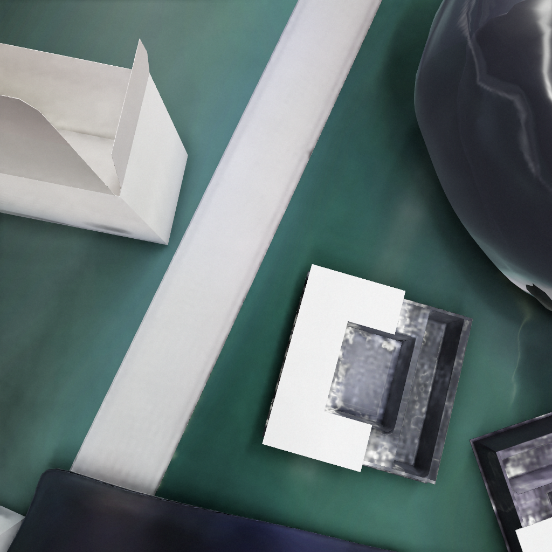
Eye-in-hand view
Q: how far away is the spot at column 199, row 456 from the white carton located at column 90, row 157
Use a full sentence.
A: The distance of the white carton located at column 90, row 157 from the spot at column 199, row 456 is about 0.164 m.
Q: depth of the white carton located at column 90, row 157
Use a full sentence.
A: From the look of it, the white carton located at column 90, row 157 is 0.281 m from the camera.
Q: I need to know: is the spot at column 350, row 142 over 0.5 m from the camera? (yes/no)
A: No
Q: What is the true 3D distance from the spot at column 145, row 546 to the spot at column 3, row 519? Use a full sentence.
A: Measured in 3D, the distance from the spot at column 145, row 546 to the spot at column 3, row 519 is 0.066 m.
Q: Which lies at the greater depth: the spot at column 342, row 131 or the spot at column 145, row 546? Use a full sentence.
A: Comparing the spot at column 342, row 131 with the spot at column 145, row 546, the object at greater depth is the spot at column 342, row 131.
Q: Depth to the spot at column 53, row 11, please. Use a full sentence.
A: The spot at column 53, row 11 appears at a camera distance of 0.294 m.
Q: From this vantage point, how far off is the spot at column 199, row 456? Use a full sentence.
A: The spot at column 199, row 456 appears at a camera distance of 0.264 m.
